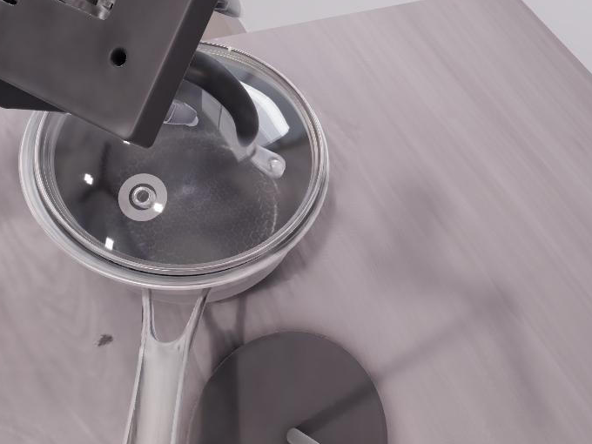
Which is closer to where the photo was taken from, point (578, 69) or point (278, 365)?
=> point (278, 365)
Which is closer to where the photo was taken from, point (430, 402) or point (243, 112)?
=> point (243, 112)
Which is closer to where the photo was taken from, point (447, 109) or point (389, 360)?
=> point (389, 360)
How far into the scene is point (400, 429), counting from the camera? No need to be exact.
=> 23 cm
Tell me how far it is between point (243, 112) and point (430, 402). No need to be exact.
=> 23 cm
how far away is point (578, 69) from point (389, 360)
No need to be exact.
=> 45 cm
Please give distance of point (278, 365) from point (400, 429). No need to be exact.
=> 10 cm
